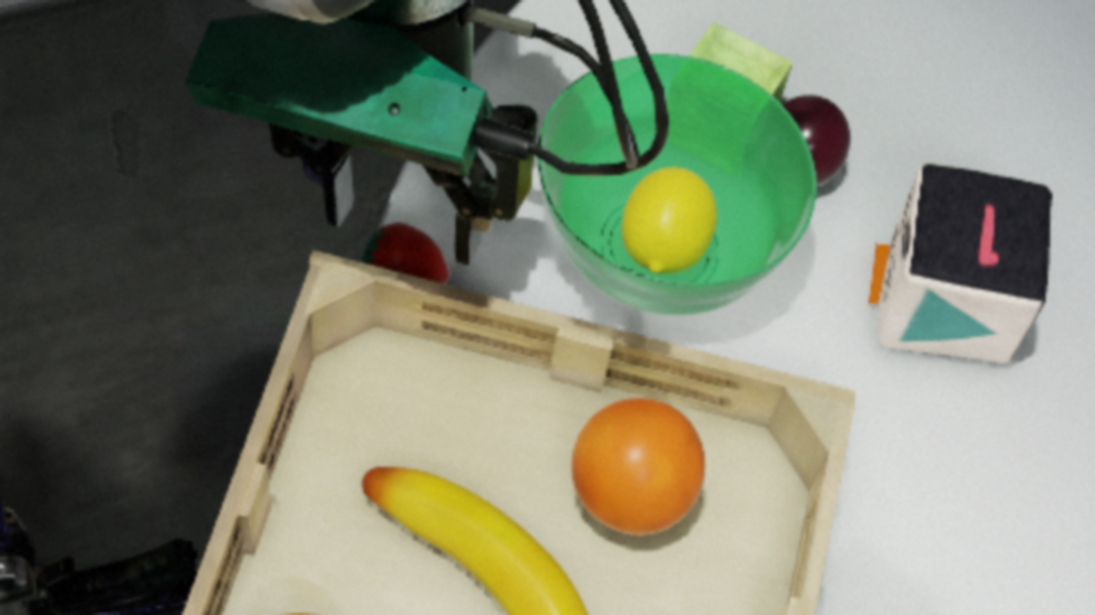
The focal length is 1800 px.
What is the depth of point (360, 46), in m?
0.80
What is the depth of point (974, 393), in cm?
103.2
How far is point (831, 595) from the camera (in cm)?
96.7
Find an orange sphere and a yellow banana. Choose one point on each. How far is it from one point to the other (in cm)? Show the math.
Orange sphere: pixel (624, 447), depth ≈ 90.6 cm
Yellow banana: pixel (519, 571), depth ≈ 90.7 cm
Difference across the image ≈ 8.2 cm
Depth difference = 90.7 - 90.6 = 0.1 cm
Distance = sqrt(difference across the image^2 + depth difference^2) = sqrt(8.2^2 + 0.1^2) = 8.2 cm
